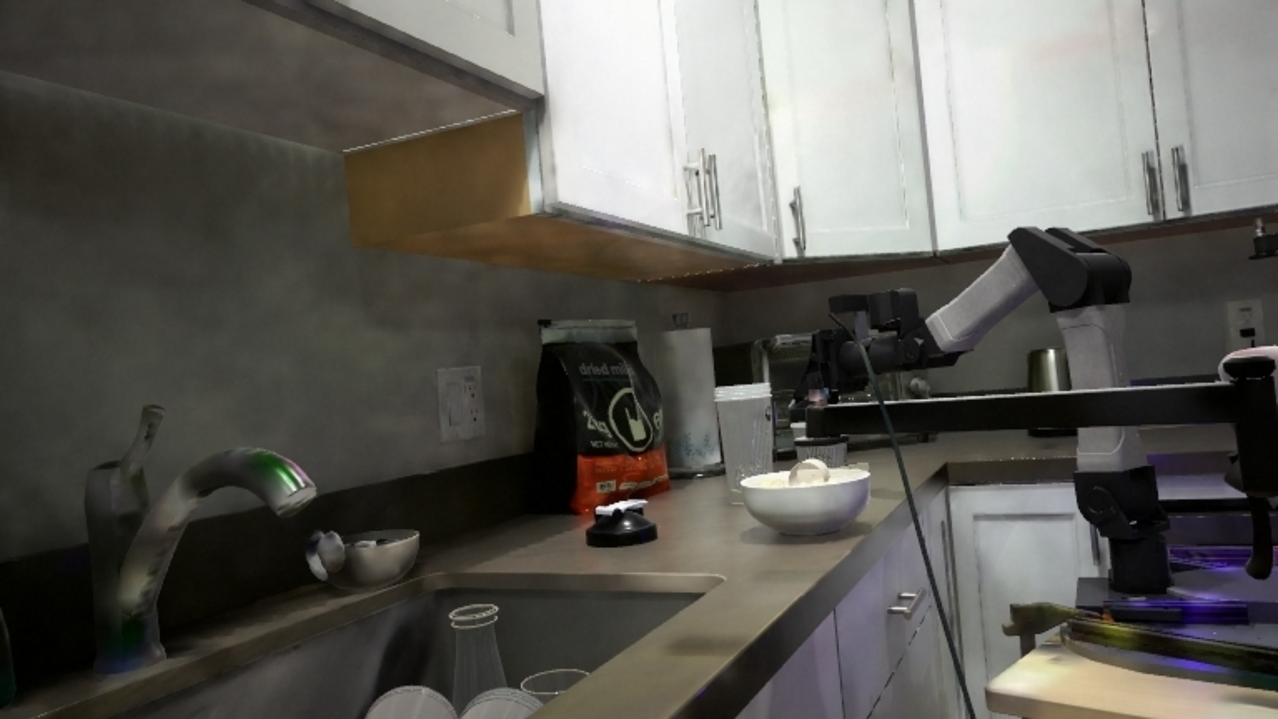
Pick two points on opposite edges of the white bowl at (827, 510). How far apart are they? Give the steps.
Actual span ≈ 15.2 cm
Opposite edges: (744, 504), (868, 504)
Span in the image = 868 − 744 = 124 px
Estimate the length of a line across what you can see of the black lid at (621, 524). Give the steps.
Actual span ≈ 8.1 cm
Opposite edges: (594, 524), (655, 524)
Span in the image = 655 − 594 = 61 px
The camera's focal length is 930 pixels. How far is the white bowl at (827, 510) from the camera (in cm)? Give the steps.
Distance from the camera = focal length × actual span / span in the image = 930 × 15.2 / 124 = 114.0 cm
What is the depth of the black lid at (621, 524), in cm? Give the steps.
Distance from the camera = focal length × actual span / span in the image = 930 × 8.1 / 61 = 123.5 cm
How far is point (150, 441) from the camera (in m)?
0.823
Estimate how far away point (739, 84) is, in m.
1.874
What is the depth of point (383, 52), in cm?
92.0
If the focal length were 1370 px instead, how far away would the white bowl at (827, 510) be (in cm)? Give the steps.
Distance from the camera = focal length × actual span / span in the image = 1370 × 15.2 / 124 = 167.9 cm
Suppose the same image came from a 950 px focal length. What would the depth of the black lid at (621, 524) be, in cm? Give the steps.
Distance from the camera = focal length × actual span / span in the image = 950 × 8.1 / 61 = 126.1 cm
